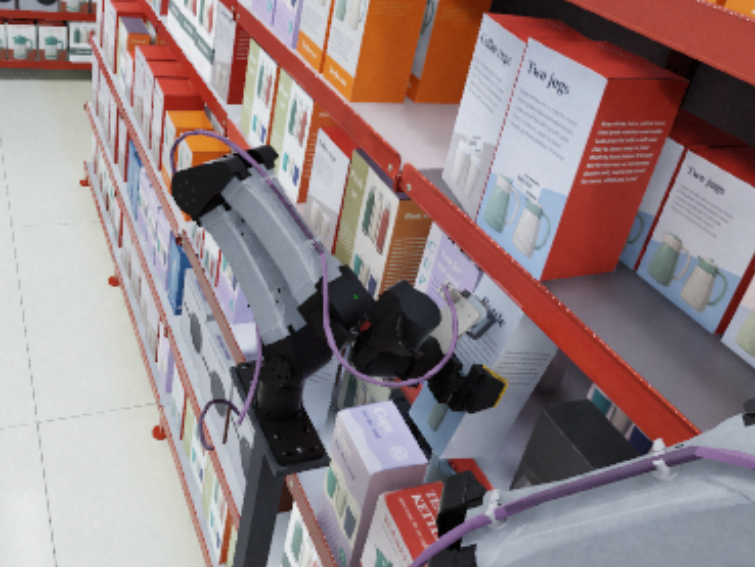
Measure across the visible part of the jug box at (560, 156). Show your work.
Actual span ≈ 19.3 cm
Edge pixels: (501, 133), (646, 190)
Apparent span = √((646 - 501)² + (190 - 133)²) = 156 px
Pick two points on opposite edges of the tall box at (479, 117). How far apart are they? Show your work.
Actual span ≈ 27.6 cm
Edge pixels: (442, 177), (542, 18)
Apparent span = √((542 - 442)² + (177 - 18)²) = 188 px
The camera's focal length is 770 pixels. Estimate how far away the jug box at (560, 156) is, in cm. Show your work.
Depth = focal length · actual span / apparent span = 770 · 19.3 / 156 = 95.3 cm
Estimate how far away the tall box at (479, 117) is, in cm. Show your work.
Depth = focal length · actual span / apparent span = 770 · 27.6 / 188 = 113.0 cm
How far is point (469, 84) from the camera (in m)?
1.111
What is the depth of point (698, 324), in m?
0.944
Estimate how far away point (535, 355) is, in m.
1.000
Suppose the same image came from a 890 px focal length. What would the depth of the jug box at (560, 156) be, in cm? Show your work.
Depth = focal length · actual span / apparent span = 890 · 19.3 / 156 = 110.1 cm
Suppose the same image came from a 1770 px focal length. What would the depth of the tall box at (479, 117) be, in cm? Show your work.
Depth = focal length · actual span / apparent span = 1770 · 27.6 / 188 = 259.9 cm
